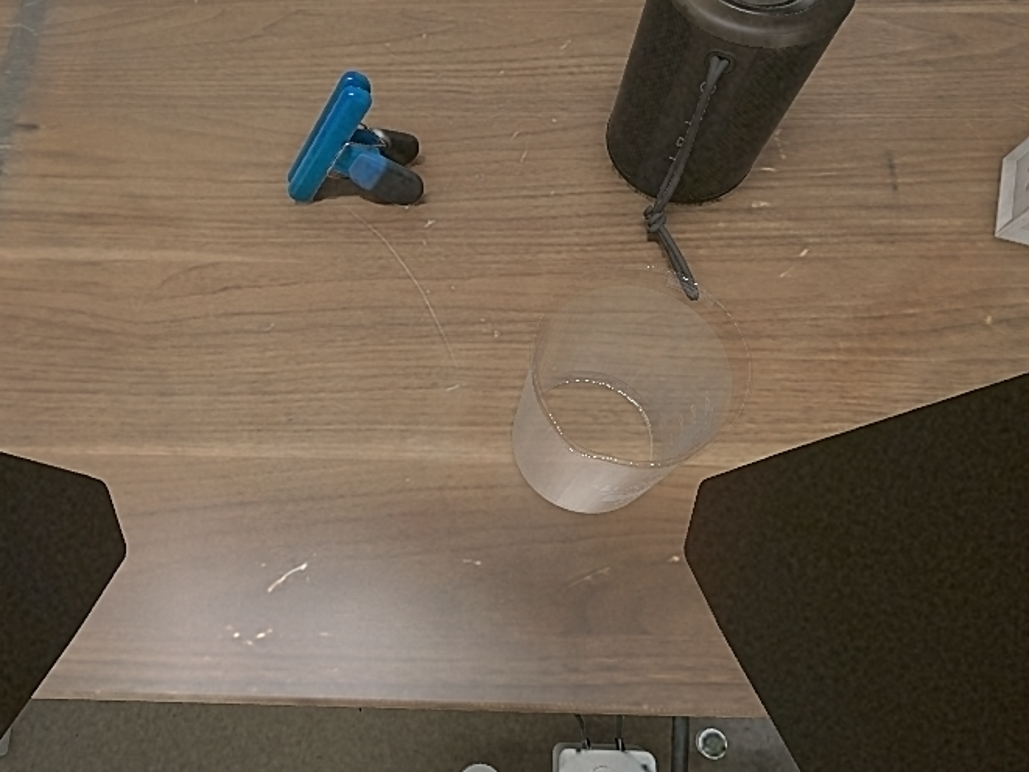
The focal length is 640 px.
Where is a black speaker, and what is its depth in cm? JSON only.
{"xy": [727, 70], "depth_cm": 26.2}
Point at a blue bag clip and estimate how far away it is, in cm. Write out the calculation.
Pixel: (374, 170)
Edge pixels: (355, 183), (359, 73)
Span in pixels = √((359 - 355)² + (183 - 73)²) = 110 px
True span ≈ 5.3 cm
Depth = focal length × true span / span in pixels = 640 × 5.3 / 110 = 30.8 cm
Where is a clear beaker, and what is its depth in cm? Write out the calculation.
Pixel: (671, 360)
Edge pixels: (513, 448), (728, 309)
Span in pixels = √((728 - 513)² + (448 - 309)²) = 256 px
True span ≈ 10.2 cm
Depth = focal length × true span / span in pixels = 640 × 10.2 / 256 = 25.5 cm
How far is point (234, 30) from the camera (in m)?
0.384
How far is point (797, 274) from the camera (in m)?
0.330
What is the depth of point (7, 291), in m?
0.334
